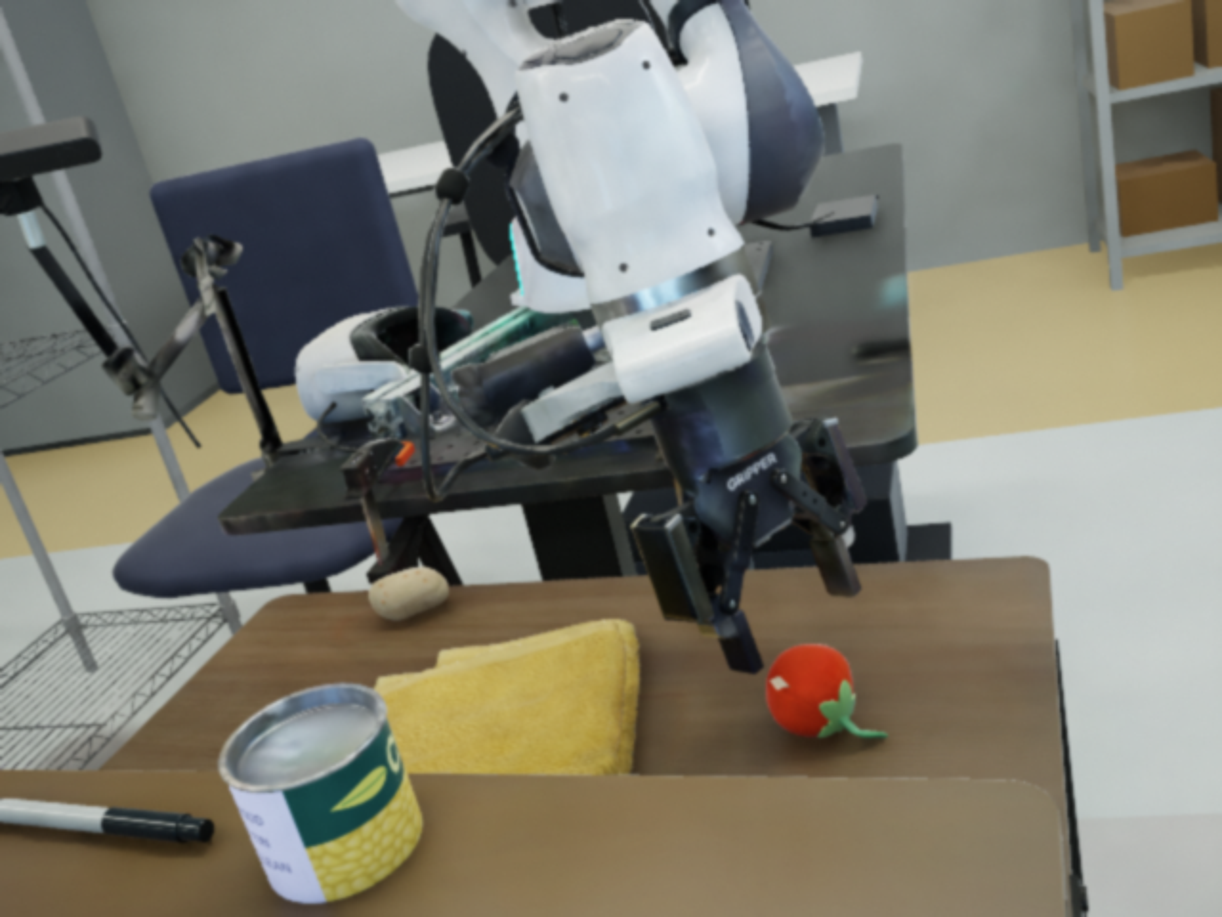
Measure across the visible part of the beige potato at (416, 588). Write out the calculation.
True size ≈ 5.9 cm
Opposite edges: (372, 606), (444, 577)
Size in pixels = √((444 - 372)² + (606 - 577)²) = 78 px
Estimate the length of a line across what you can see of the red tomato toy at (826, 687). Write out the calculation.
True size ≈ 5.1 cm
Opposite edges: (826, 645), (826, 736)
Size in pixels = 736 - 645 = 91 px
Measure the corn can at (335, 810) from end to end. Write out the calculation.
True size ≈ 8.4 cm
Opposite edges: (283, 697), (370, 886)
Size in pixels = √((370 - 283)² + (886 - 697)²) = 208 px
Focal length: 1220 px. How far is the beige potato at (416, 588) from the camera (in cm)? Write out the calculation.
Depth = focal length × true size / size in pixels = 1220 × 5.9 / 78 = 92.3 cm
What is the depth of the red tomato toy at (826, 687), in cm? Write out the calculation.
Depth = focal length × true size / size in pixels = 1220 × 5.1 / 91 = 68.4 cm
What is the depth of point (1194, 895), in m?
1.416
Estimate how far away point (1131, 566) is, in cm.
208.0
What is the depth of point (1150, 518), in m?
2.210
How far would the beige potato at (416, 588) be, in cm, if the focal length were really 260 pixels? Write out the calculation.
Depth = focal length × true size / size in pixels = 260 × 5.9 / 78 = 19.7 cm
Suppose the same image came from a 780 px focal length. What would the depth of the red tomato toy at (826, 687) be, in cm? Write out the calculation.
Depth = focal length × true size / size in pixels = 780 × 5.1 / 91 = 43.7 cm
